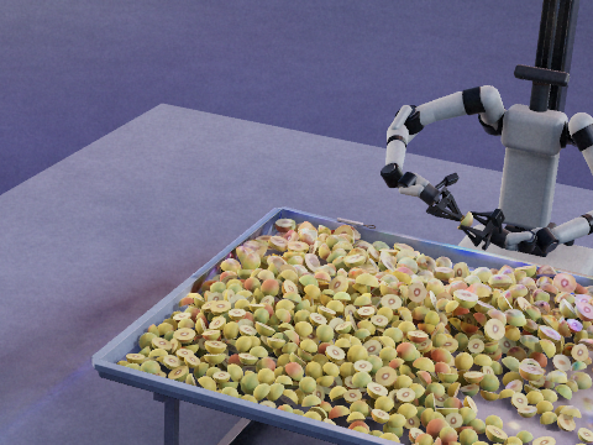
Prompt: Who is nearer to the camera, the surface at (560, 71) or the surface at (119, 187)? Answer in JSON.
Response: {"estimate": "surface at (560, 71)"}

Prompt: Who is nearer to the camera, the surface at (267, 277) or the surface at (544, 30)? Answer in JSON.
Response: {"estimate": "surface at (267, 277)"}

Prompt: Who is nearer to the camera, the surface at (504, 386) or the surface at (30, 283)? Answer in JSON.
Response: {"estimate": "surface at (504, 386)"}

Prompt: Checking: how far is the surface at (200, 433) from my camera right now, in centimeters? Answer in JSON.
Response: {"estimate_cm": 412}

